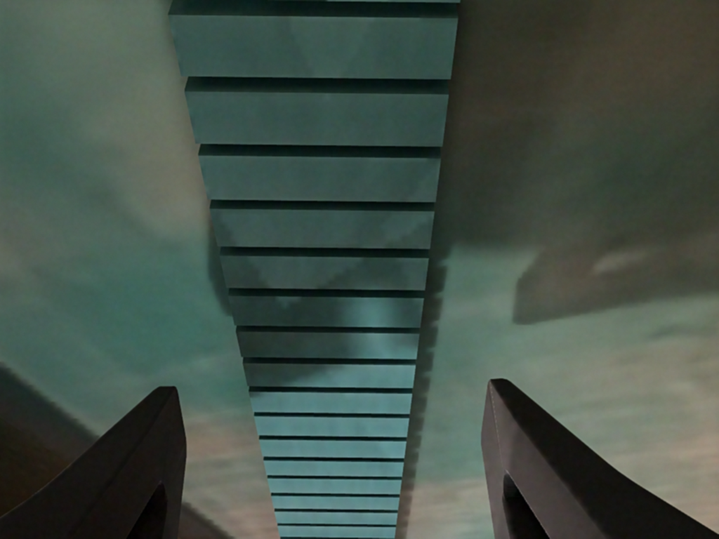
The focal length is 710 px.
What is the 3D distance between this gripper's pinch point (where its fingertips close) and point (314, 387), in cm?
0.5

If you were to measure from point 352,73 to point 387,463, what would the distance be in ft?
0.283

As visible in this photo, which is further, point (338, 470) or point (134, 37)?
point (338, 470)

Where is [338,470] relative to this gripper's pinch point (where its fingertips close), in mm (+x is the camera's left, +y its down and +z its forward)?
(0, 16, 22)

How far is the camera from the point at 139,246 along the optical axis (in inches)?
4.48

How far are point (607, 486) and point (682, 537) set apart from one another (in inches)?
0.41

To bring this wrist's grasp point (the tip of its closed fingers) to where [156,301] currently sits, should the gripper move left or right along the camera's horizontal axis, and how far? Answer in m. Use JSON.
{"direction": "left", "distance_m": 0.032}

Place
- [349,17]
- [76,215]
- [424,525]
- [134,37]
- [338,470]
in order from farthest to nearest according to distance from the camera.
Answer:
[424,525] → [338,470] → [76,215] → [134,37] → [349,17]

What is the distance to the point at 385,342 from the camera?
0.342 feet

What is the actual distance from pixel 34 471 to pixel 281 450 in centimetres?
6.9

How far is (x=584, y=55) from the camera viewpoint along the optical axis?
0.087 m

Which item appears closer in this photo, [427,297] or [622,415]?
[427,297]

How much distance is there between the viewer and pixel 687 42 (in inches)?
3.35

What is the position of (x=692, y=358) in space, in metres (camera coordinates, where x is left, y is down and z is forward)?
(-0.064, 0.017, 0.136)

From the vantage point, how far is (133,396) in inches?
5.87

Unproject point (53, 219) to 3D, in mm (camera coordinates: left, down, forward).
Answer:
(47, -8, 109)

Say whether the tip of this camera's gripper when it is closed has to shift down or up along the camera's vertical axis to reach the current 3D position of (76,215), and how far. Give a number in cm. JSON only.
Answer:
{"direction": "up", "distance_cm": 3.1}

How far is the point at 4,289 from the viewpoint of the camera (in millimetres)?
122

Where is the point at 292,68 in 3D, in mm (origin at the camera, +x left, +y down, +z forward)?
(7, -20, 69)

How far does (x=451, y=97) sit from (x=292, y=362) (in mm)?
46

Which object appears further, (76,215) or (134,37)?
(76,215)

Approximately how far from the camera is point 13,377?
0.144m

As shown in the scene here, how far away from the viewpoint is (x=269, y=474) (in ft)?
0.455

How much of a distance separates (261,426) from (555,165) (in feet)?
0.216

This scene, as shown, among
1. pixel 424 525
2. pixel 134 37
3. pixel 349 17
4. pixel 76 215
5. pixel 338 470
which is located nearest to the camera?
pixel 349 17

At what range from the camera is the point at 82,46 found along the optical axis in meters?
0.086

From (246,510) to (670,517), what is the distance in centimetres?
14.5
